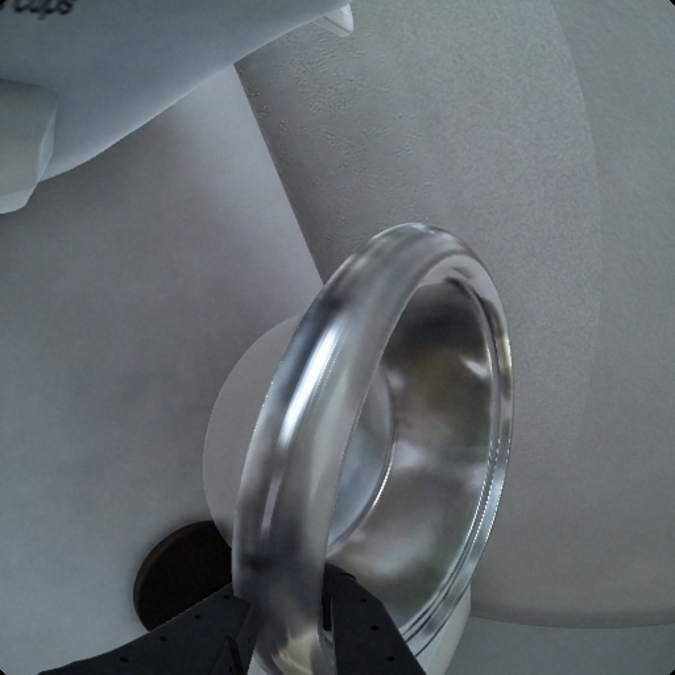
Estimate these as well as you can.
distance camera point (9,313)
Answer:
Roughly 0.105 meters.
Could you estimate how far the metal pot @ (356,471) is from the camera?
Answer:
Roughly 0.219 meters.
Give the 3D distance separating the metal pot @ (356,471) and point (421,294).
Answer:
Roughly 0.134 meters.
